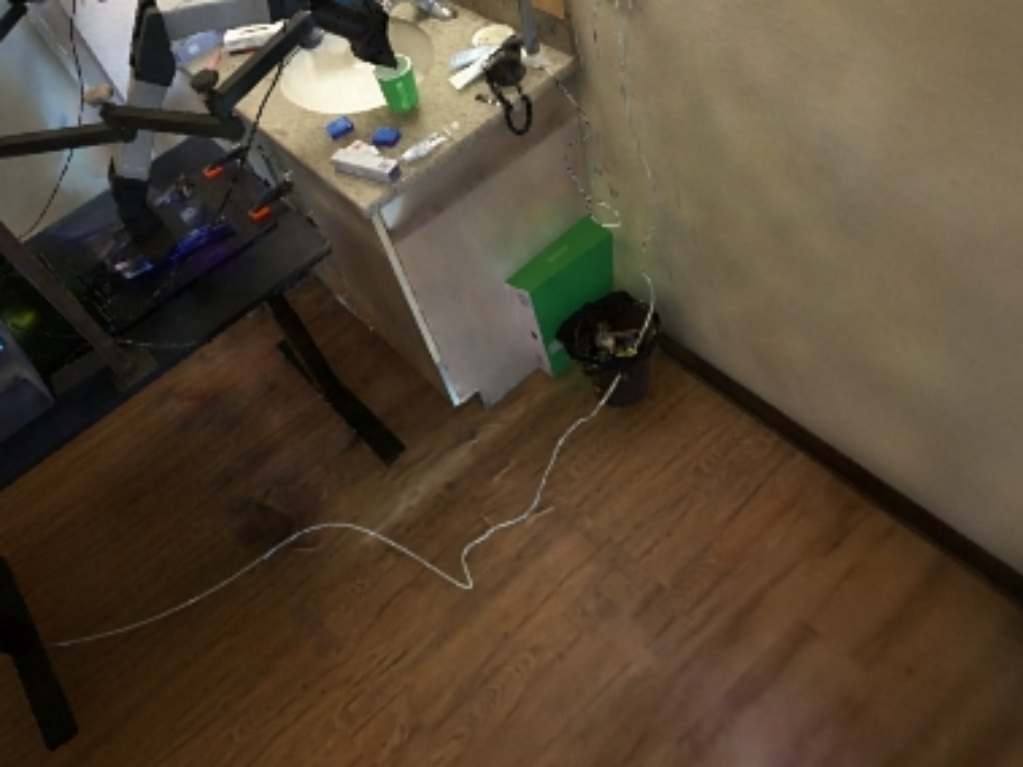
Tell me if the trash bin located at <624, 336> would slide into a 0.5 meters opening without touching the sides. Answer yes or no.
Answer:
yes
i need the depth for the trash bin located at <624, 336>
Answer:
The trash bin located at <624, 336> sits about 1.92 meters away.
